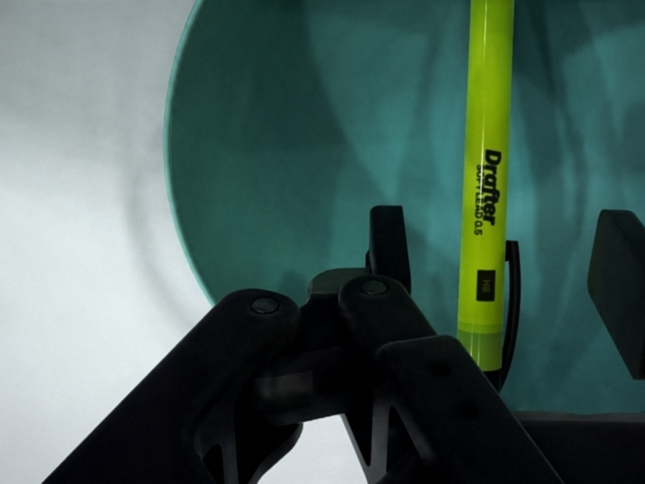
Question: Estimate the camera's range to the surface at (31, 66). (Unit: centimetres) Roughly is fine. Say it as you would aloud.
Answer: twenty-four centimetres

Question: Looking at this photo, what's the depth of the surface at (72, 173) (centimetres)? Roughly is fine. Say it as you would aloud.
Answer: twenty-five centimetres

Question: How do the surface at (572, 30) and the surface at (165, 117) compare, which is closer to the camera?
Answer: the surface at (165, 117)

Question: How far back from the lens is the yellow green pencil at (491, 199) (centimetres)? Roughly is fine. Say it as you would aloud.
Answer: twenty centimetres

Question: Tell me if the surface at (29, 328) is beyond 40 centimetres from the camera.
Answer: no

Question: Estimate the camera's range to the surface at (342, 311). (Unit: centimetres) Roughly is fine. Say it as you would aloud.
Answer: twelve centimetres

